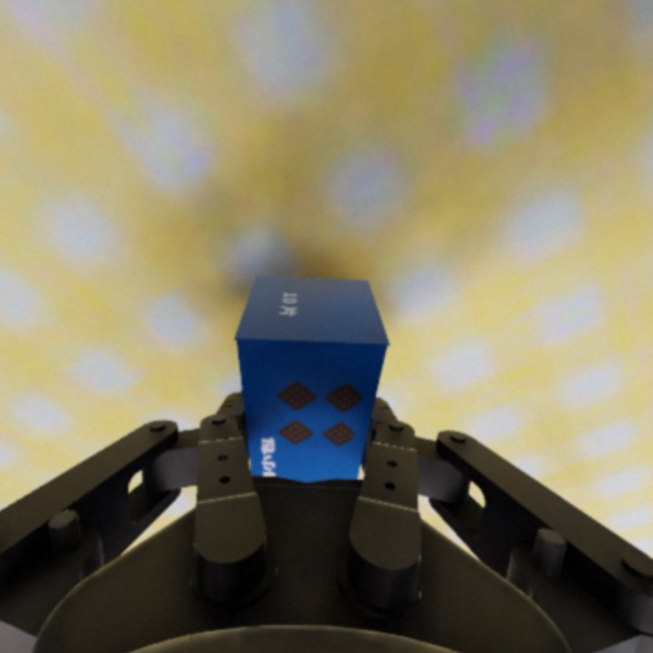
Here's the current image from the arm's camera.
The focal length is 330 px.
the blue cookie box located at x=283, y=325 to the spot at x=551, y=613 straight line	8.7 cm
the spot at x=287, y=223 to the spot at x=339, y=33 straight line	6.6 cm
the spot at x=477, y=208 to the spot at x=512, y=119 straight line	3.2 cm
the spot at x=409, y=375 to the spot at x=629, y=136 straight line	13.4 cm
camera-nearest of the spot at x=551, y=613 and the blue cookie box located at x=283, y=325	The spot at x=551, y=613
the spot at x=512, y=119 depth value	13.5 cm
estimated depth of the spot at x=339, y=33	11.8 cm
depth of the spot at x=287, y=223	14.6 cm
